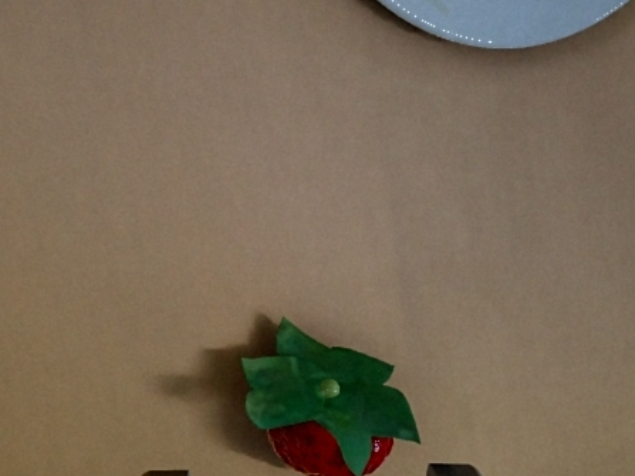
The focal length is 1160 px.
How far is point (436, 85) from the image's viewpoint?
31.9cm

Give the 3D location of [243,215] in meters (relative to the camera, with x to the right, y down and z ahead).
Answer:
(-0.019, -0.006, 0.296)

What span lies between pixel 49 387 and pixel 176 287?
4.0cm

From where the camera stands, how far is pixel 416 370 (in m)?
0.34

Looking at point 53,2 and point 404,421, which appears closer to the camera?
point 53,2

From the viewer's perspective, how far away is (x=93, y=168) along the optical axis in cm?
27.1

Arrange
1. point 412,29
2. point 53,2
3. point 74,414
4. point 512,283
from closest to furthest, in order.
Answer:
point 53,2
point 74,414
point 412,29
point 512,283

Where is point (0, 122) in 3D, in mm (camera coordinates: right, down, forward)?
(-70, -26, 257)

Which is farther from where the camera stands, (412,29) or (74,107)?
(412,29)

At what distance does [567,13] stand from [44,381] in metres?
0.17

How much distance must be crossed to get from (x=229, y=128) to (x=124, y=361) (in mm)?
63

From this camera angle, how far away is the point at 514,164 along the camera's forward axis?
34.1 cm

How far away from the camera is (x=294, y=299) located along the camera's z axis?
12.21 inches

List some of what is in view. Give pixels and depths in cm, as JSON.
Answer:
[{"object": "red strawberry", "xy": [337, 404], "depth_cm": 29.2}]

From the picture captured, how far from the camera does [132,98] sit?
273 millimetres

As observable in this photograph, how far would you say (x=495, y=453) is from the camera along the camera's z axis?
36.4cm

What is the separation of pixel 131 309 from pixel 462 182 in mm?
104

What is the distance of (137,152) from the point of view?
0.907ft
